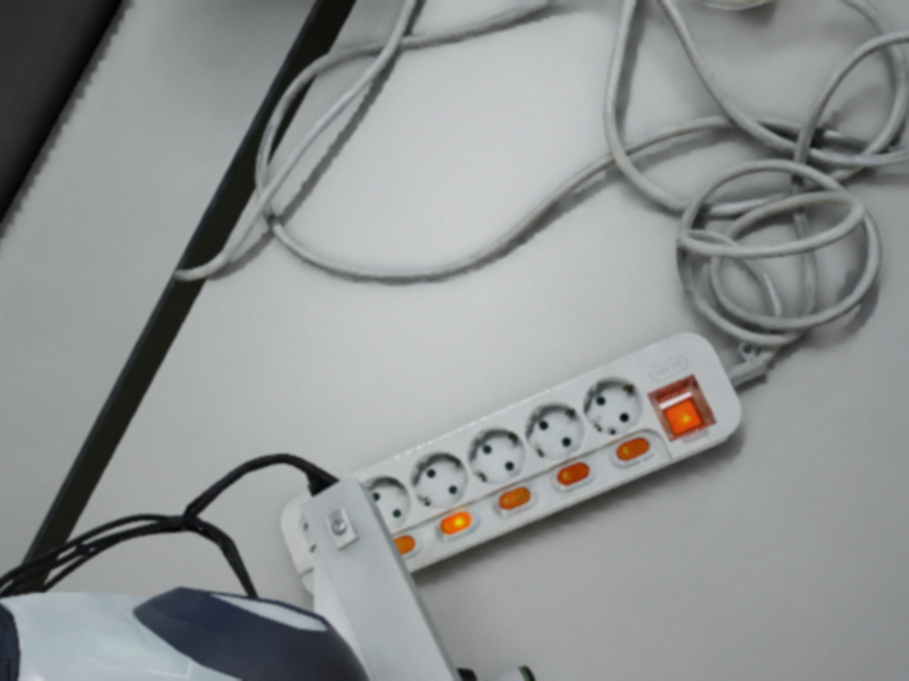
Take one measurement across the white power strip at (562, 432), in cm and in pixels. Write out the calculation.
True size: about 7.6 cm
Edges: (544, 391), (590, 496)
Size in pixels = sqrt((590 - 544)^2 + (496 - 391)^2) = 115 px
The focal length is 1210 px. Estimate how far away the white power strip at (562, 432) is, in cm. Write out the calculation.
Distance = focal length * true size / size in pixels = 1210 * 7.6 / 115 = 80.0 cm
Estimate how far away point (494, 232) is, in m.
0.879
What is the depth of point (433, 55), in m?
0.911
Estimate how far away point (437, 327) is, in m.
0.875
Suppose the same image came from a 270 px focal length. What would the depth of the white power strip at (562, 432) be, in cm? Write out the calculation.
Distance = focal length * true size / size in pixels = 270 * 7.6 / 115 = 17.8 cm
